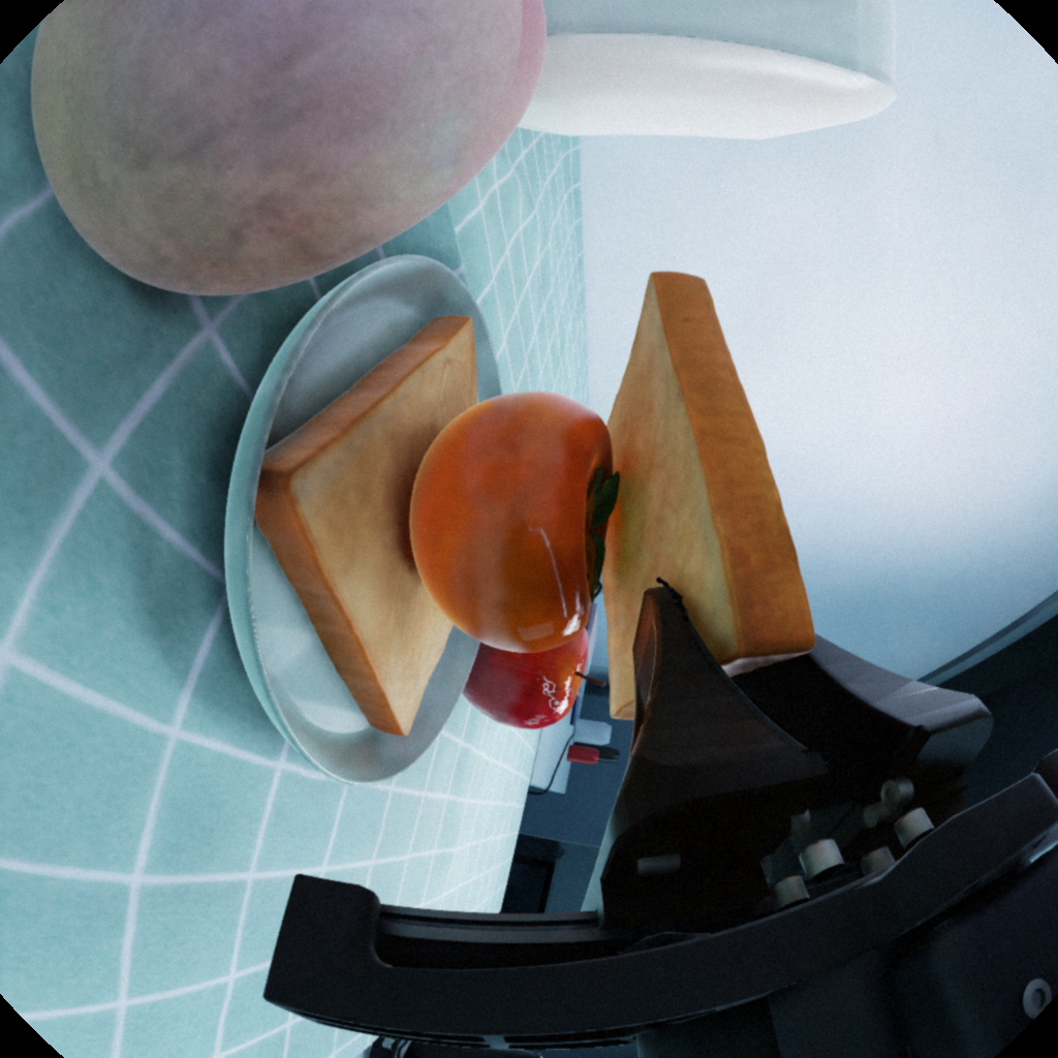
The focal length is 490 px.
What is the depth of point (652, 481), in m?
0.13
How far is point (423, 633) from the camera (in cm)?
17.0
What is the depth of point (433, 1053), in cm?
17.9
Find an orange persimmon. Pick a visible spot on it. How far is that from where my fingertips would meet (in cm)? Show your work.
Where the fingertips would meet: at (689, 614), depth ≈ 11.8 cm
Orange persimmon: at (499, 486), depth ≈ 11.9 cm
Ahead = object depth - fingertip depth = 11.9 - 11.8 = 0.1 cm
Right of the fingertips ≈ -4.8 cm
Down from the fingertips ≈ -3.2 cm
Total distance = √(ahead² + right² + down²) = √(0.1² + (-4.8)² + (-3.2)²) = 5.8 cm
